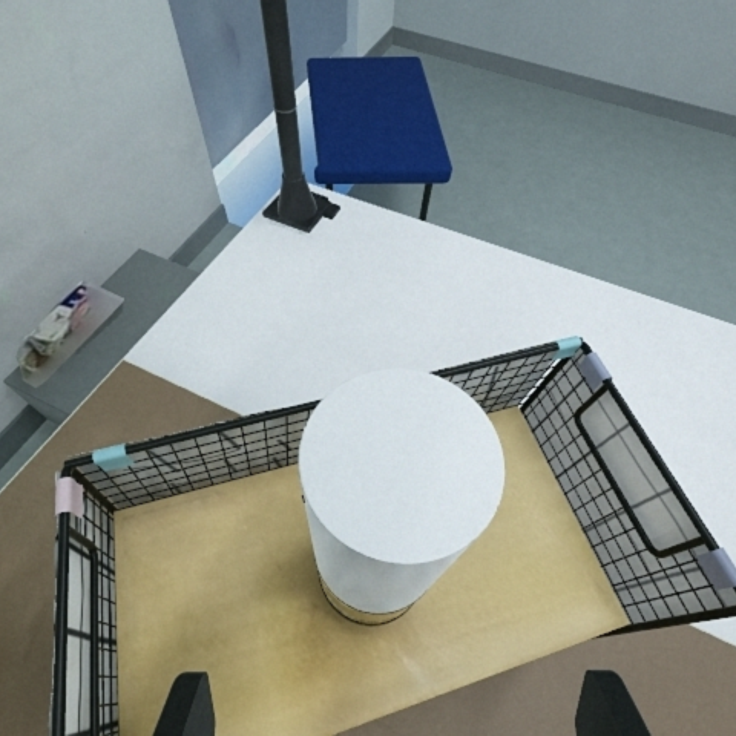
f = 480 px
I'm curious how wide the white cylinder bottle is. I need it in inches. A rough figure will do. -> About 2 inches.
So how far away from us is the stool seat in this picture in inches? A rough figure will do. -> About 54 inches.
